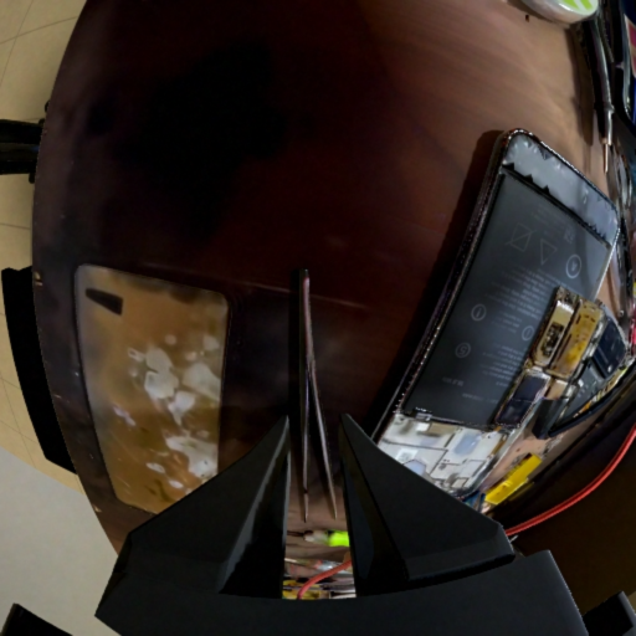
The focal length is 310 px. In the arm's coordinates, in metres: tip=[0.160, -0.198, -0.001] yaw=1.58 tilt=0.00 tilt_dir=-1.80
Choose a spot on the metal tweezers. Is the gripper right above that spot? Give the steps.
Metal tweezers: pixel (304, 355)
Spot straight below the gripper: (313, 399)
Offset right in the image ≈ -0.002 m
Offset up in the image ≈ 0.024 m
Image right, in the arm's axes = (cos(yaw), sin(yaw)) = (cos(1.58), sin(1.58)) = (-0.009, 1.000)
Image up, in the arm's axes = (-sin(yaw), cos(yaw)) = (-1.000, -0.009)
Move = offset right · image right + offset up · image up = -0.002 · (-0.009, 1.000) + 0.024 · (-1.000, -0.009) = (-0.024, -0.002) m
Goal = tip + move = (0.160, -0.198) + (-0.024, -0.002) = (0.136, -0.200) m
Length of the move = √((-0.024)² + (-0.002)²) = 0.024 m
Lined up (within 0.02 m)? 0.024 ≥ 0.02, so no
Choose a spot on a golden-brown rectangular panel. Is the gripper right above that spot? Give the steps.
Golden-brown rectangular panel: pixel (139, 323)
Spot straight below the gripper: (313, 399)
Offset right in the image ≈ -0.068 m
Offset up in the image ≈ 0.038 m
Image right, in the arm's axes = (cos(yaw), sin(yaw)) = (cos(1.58), sin(1.58)) = (-0.009, 1.000)
Image up, in the arm's axes = (-sin(yaw), cos(yaw)) = (-1.000, -0.009)
Move = offset right · image right + offset up · image up = -0.068 · (-0.009, 1.000) + 0.038 · (-1.000, -0.009) = (-0.037, -0.068) m
Goal = tip + move = (0.160, -0.198) + (-0.037, -0.068) = (0.123, -0.266) m
Length of the move = √((-0.037)² + (-0.068)²) = 0.077 m
Lined up (within 0.02 m)? 0.077 ≥ 0.02, so no
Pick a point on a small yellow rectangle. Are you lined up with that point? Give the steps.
Small yellow rectangle: pixel (519, 470)
Spot straight below the gripper: (313, 399)
Offset right in the image ≈ 0.125 m
Offset up in the image ≈ -0.066 m
Image right, in the arm's axes = (cos(yaw), sin(yaw)) = (cos(1.58), sin(1.58)) = (-0.009, 1.000)
Image up, in the arm's axes = (-sin(yaw), cos(yaw)) = (-1.000, -0.009)
Move = offset right · image right + offset up · image up = 0.125 · (-0.009, 1.000) + (-0.066) · (-1.000, -0.009) = (0.065, 0.126) m
Goal = tip + move = (0.160, -0.198) + (0.065, 0.126) = (0.225, -0.072) m
Length of the move = √(0.065² + 0.126²) = 0.142 m
Lined up (within 0.02 m)? 0.142 ≥ 0.02, so no
